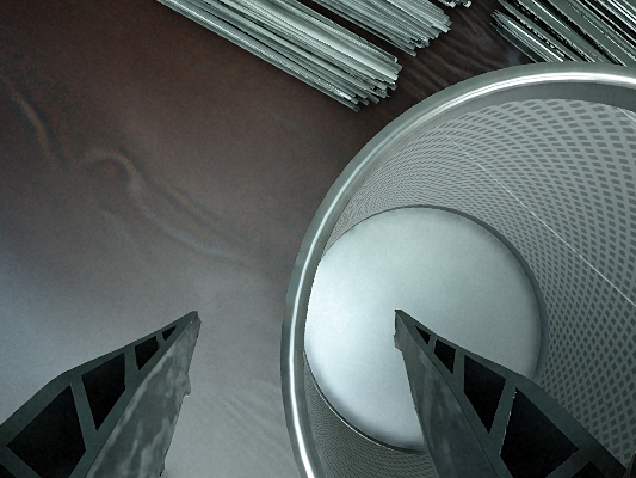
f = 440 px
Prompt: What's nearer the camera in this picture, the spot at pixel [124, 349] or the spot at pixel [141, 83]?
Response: The spot at pixel [124, 349].

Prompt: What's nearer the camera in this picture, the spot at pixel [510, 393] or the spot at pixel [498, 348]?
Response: The spot at pixel [510, 393].

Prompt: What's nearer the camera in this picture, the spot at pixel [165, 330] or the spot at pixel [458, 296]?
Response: The spot at pixel [165, 330].

